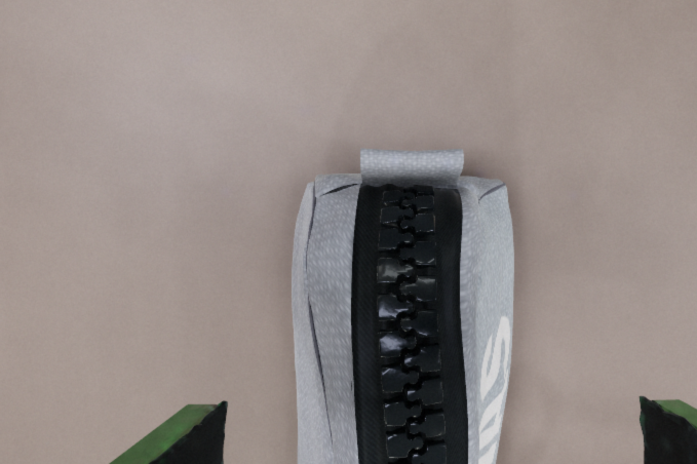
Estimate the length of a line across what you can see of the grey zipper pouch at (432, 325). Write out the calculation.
True span: about 7.7 cm
Edges: (293, 325), (512, 325)
Span in the image = 512 - 293 = 219 px
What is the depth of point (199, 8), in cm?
17.7
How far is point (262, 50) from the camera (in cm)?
18.0
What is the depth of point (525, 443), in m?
0.20
